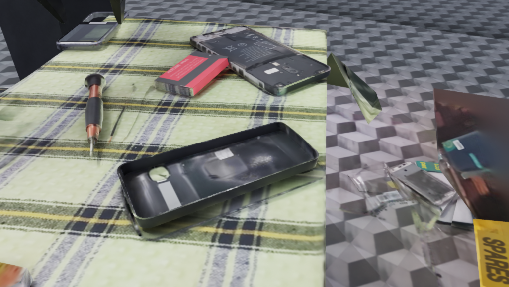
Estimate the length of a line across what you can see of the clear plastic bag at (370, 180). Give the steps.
Real size ~ 10.4 cm
Edge pixels: (350, 179), (392, 182)
Size in pixels = sqrt((392 - 350)**2 + (182 - 179)**2) = 42 px
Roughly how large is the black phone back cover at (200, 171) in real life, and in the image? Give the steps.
Real size ~ 12.7 cm
Edge pixels: (127, 199), (300, 135)
Size in pixels = sqrt((300 - 127)**2 + (199 - 135)**2) = 184 px
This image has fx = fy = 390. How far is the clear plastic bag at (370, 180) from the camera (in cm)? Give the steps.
Distance = focal length * real size / size in pixels = 390 * 10.4 / 42 = 96.6 cm
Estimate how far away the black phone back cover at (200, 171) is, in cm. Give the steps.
Distance = focal length * real size / size in pixels = 390 * 12.7 / 184 = 26.9 cm
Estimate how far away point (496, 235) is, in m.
0.483
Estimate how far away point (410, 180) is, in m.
0.980
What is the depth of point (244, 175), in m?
0.259
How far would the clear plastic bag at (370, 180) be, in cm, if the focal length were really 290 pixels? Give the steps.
Distance = focal length * real size / size in pixels = 290 * 10.4 / 42 = 71.8 cm
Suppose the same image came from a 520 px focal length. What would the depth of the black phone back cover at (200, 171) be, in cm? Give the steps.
Distance = focal length * real size / size in pixels = 520 * 12.7 / 184 = 35.9 cm
